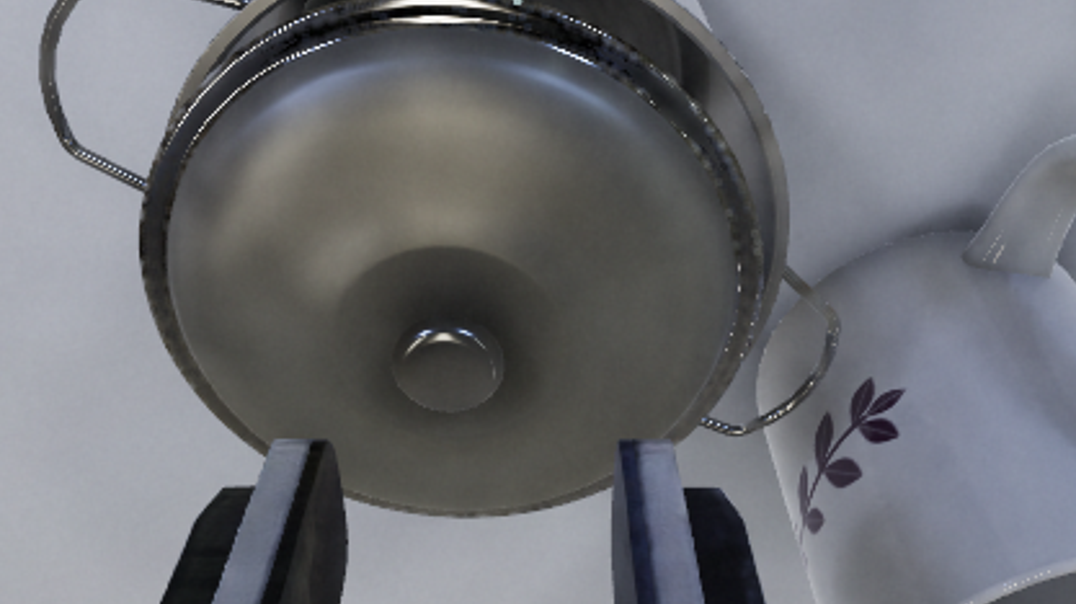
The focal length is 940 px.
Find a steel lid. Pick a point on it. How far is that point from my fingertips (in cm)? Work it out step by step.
Where the fingertips would meet: at (476, 487), depth ≈ 11.9 cm
Steel lid: at (303, 277), depth ≈ 13.3 cm
Ahead = object depth − fingertip depth = 13.3 − 11.9 = 1.4 cm
Right of the fingertips ≈ -2.5 cm
Down from the fingertips ≈ -2.8 cm
Total distance = √(ahead² + right² + down²) = √(1.4² + (-2.5)² + (-2.8)²) = 4.0 cm
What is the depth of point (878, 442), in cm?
18.1
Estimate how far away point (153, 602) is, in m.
0.30
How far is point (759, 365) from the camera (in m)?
0.24
